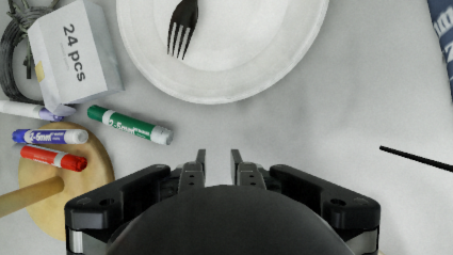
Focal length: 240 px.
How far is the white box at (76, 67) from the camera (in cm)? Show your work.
Actual span ≈ 12.0 cm
Edges: (59, 8), (86, 102)
Span in the image = √((86 − 59)² + (102 − 8)²) = 98 px
Depth = focal length × actual span ÷ span in the image = 240 × 12.0 ÷ 98 = 29.4 cm
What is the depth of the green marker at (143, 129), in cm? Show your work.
Actual span ≈ 9.2 cm
Edges: (103, 116), (172, 139)
Span in the image = √((172 − 103)² + (139 − 116)²) = 73 px
Depth = focal length × actual span ÷ span in the image = 240 × 9.2 ÷ 73 = 30.2 cm
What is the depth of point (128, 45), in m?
0.276
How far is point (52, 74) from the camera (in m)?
0.304
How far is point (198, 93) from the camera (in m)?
0.253
